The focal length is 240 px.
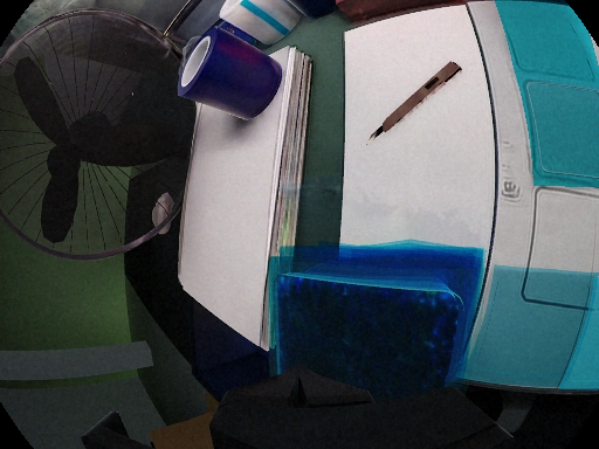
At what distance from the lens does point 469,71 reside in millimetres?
193

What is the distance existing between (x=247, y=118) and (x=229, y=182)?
117 millimetres

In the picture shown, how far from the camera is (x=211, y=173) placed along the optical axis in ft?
1.492

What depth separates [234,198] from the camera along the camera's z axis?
0.394 metres

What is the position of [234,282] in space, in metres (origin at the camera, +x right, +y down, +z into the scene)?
(-0.109, 0.097, 0.384)

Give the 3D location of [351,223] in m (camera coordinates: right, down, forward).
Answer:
(0.066, -0.001, 0.297)

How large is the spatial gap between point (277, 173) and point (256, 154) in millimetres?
57

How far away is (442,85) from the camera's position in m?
0.218

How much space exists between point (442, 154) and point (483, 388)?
33.19 inches

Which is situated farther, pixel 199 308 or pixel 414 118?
pixel 199 308

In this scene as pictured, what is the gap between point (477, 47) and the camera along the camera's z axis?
180 millimetres

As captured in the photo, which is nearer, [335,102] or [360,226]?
[360,226]

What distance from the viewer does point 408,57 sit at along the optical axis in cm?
24.3

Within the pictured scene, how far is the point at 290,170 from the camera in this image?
0.351 m

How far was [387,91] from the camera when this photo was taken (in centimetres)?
26.6

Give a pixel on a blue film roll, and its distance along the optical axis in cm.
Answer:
(254, 77), 30.2 cm

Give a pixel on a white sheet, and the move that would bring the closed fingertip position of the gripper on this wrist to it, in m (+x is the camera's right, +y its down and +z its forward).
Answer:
(394,192), offset (0.111, -0.124, 0.140)

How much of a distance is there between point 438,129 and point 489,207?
0.343 ft
